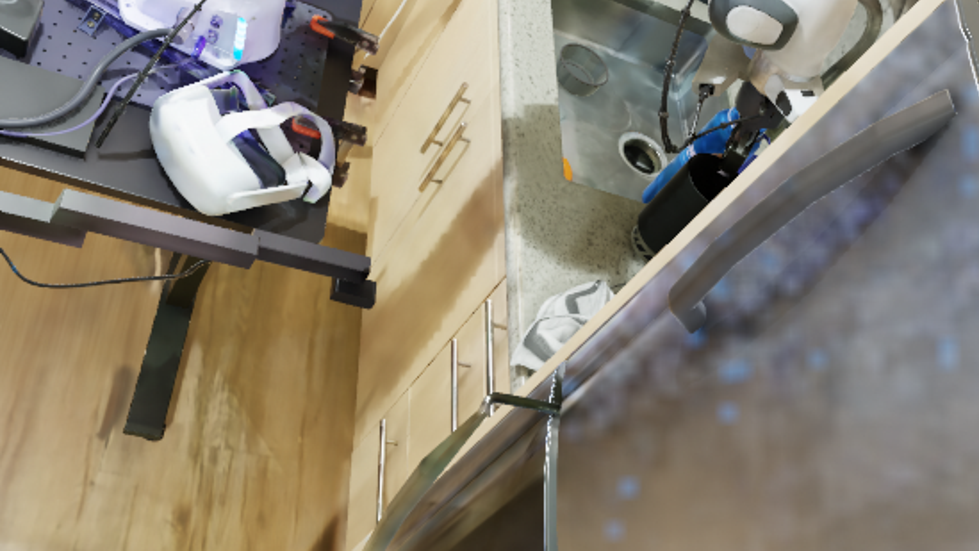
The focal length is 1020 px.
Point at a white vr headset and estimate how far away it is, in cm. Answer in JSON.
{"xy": [216, 141], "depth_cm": 131.5}
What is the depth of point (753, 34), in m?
1.283
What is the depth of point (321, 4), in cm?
168.4
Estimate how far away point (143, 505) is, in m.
1.856
